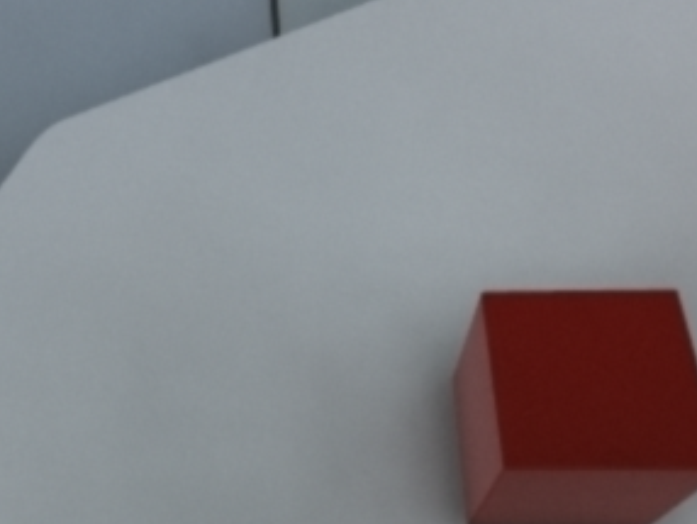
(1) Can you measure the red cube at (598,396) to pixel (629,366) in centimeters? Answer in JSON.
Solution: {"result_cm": 1.1}
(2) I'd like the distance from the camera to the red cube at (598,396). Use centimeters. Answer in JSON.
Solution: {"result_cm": 17.3}
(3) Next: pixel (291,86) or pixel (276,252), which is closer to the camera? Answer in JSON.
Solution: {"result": "pixel (276,252)"}
